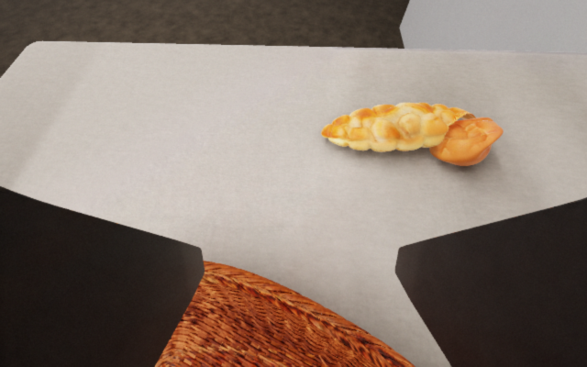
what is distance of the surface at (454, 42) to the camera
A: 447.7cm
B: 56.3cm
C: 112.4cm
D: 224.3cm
C: 112.4cm

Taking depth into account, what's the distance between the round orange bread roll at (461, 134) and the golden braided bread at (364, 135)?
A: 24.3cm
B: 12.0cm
B: 12.0cm

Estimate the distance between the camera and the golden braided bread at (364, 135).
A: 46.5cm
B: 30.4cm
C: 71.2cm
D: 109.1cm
B: 30.4cm

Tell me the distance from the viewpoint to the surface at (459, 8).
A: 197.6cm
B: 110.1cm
B: 110.1cm

